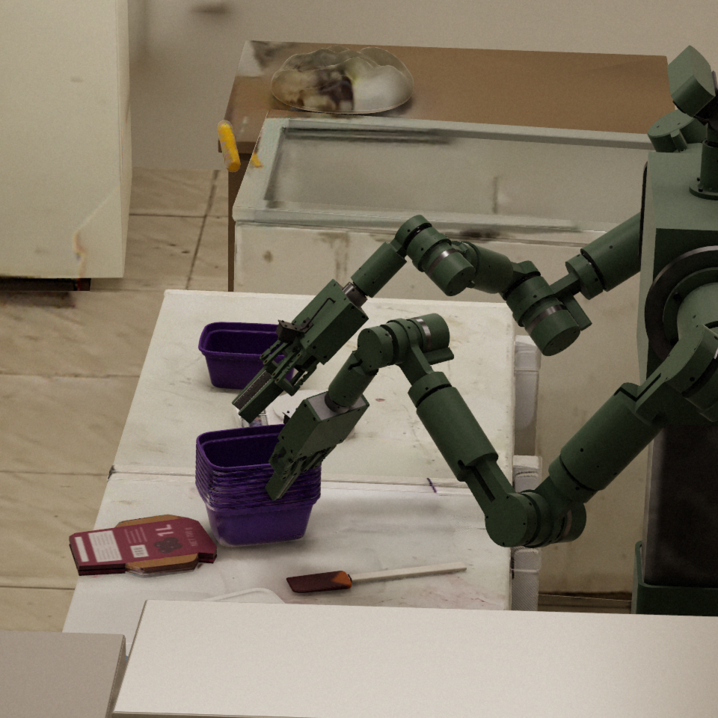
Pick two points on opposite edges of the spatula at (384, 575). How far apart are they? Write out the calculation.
Actual size ~ 25.4 cm
Edges: (289, 585), (466, 568)
Apparent size = sqrt((466 - 289)**2 + (585 - 568)**2) = 178 px
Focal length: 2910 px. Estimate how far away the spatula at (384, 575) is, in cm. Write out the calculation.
Depth = focal length * actual size / apparent size = 2910 * 25.4 / 178 = 415.2 cm
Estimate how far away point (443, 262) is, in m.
4.082
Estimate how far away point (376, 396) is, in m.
4.621
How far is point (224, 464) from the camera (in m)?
4.182
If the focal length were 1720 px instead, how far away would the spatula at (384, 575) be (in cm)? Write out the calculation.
Depth = focal length * actual size / apparent size = 1720 * 25.4 / 178 = 245.4 cm
